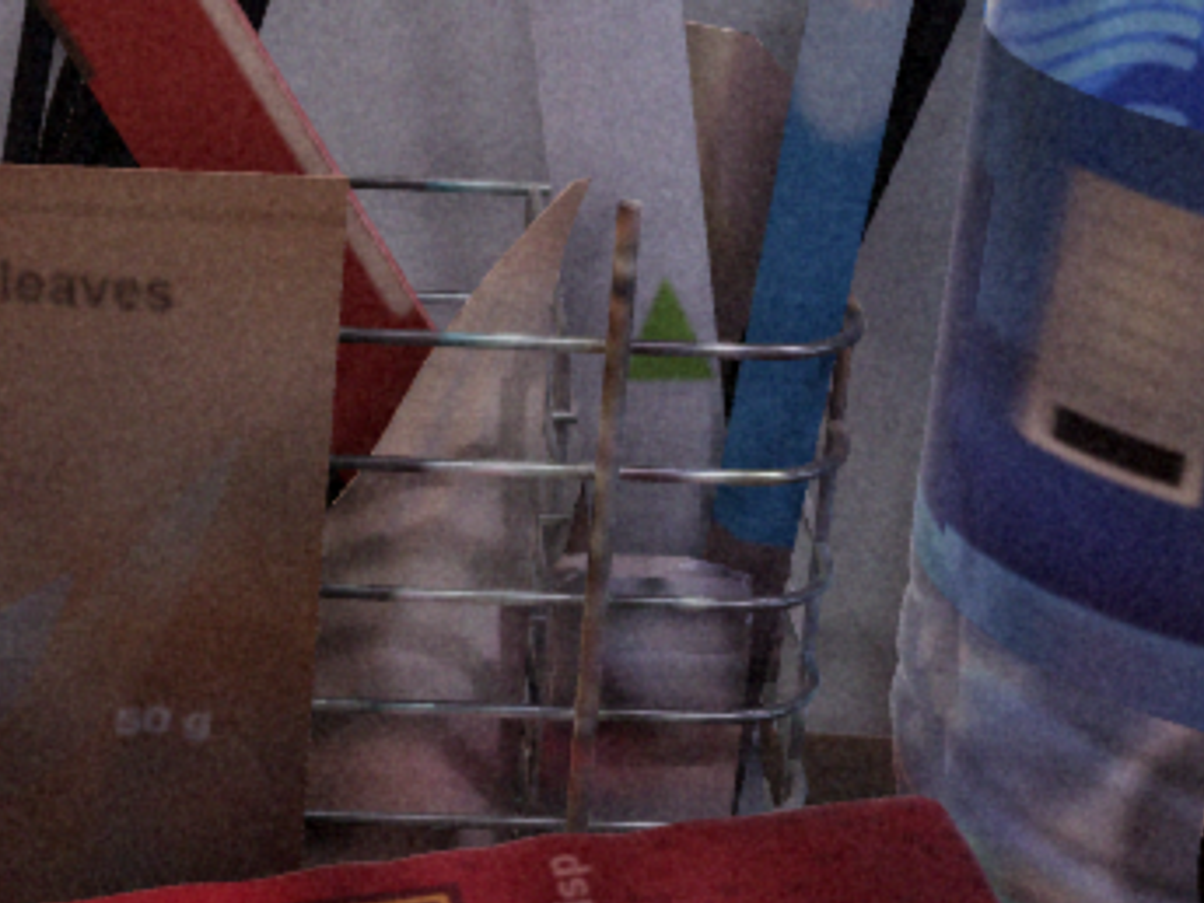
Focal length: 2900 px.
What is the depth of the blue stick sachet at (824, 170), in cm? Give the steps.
Physical size ≈ 1.7 cm
Endpoints: (777, 161), (874, 180)
Size in the image = √((874 - 777)² + (180 - 161)²) = 99 px
Depth = focal length · physical size / size in the image = 2900 · 1.7 / 99 = 49.8 cm
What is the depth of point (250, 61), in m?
0.462
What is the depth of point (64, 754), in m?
0.476
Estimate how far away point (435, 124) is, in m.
0.581
